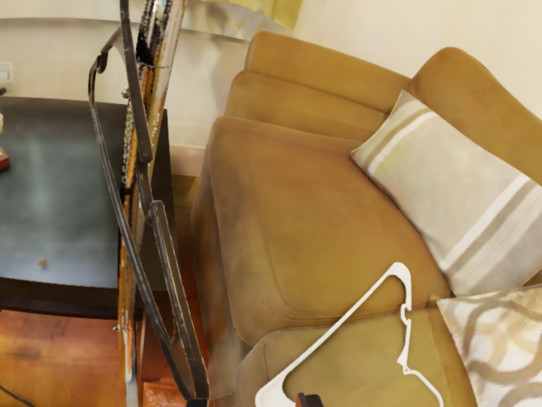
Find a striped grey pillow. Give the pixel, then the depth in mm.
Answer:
(441,172), 711 mm

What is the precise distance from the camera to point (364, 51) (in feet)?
4.093

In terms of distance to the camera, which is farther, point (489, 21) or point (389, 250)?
point (489, 21)

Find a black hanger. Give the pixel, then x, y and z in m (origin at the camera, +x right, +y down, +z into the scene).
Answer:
[180, 366], at (-0.044, 0.084, 0.142)

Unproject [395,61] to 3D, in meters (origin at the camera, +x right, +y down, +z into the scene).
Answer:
(0.607, -0.658, 1.324)

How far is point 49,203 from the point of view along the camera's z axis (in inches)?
16.49

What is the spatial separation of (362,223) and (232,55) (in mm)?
822

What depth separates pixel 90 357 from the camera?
0.638 m

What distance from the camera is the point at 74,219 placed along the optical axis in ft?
1.371

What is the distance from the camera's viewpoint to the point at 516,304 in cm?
38.1

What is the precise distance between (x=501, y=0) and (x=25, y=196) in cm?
177.1

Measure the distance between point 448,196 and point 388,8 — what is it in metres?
0.940

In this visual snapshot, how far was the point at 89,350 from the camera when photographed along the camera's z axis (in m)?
0.650

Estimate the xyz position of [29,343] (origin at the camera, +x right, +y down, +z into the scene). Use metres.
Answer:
(-0.598, 0.368, 0.581)

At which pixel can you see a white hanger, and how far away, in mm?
(273, 396), 331 mm

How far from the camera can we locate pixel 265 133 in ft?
2.766

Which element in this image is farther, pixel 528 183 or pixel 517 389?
pixel 528 183

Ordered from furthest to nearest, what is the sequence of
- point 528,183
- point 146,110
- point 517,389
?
point 528,183
point 517,389
point 146,110

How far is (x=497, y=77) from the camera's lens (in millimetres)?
1042

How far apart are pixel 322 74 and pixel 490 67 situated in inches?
33.01
